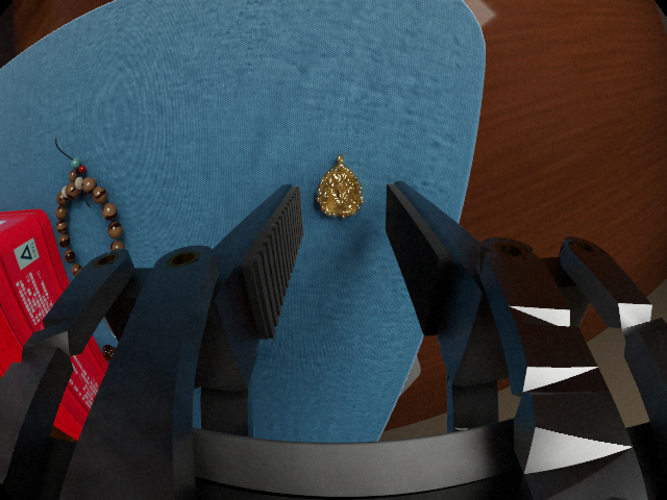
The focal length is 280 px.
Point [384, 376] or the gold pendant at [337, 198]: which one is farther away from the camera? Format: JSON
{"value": "point [384, 376]"}
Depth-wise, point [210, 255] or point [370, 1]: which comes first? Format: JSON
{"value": "point [210, 255]"}
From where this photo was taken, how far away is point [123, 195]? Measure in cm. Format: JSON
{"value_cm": 12.6}
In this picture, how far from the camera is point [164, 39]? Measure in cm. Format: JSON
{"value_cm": 9.1}
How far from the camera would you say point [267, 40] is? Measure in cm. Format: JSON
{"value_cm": 9.6}
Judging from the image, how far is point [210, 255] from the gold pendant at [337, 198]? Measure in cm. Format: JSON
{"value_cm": 8.7}
